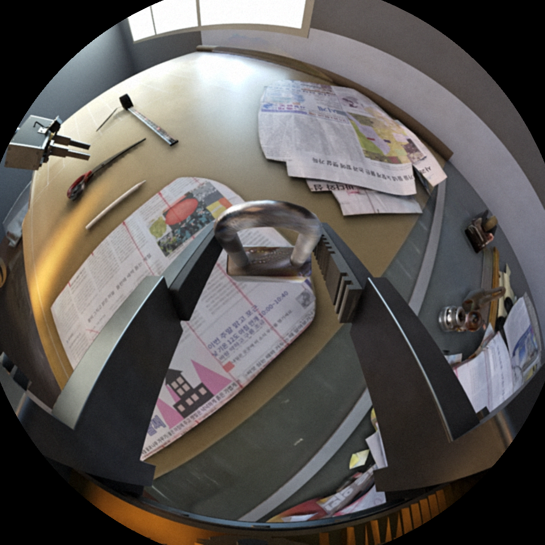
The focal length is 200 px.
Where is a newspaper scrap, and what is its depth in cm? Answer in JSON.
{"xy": [348, 487], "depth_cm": 15.6}
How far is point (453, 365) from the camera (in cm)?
23.1
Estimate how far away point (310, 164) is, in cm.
30.6
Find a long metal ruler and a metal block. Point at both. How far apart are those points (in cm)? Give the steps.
Long metal ruler: pixel (354, 419), depth ≈ 20.5 cm
Metal block: pixel (256, 271), depth ≈ 12.5 cm
Difference in the image plane ≈ 23.0 cm
Depth difference = 20.5 - 12.5 = 8.0 cm
Straight-line distance = sqrt(difference in the image plane^2 + depth difference^2) = sqrt(23.0^2 + 8.0^2) = 24.4 cm
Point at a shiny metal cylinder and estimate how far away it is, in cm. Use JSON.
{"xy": [446, 315], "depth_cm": 23.8}
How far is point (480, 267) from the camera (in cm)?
29.9
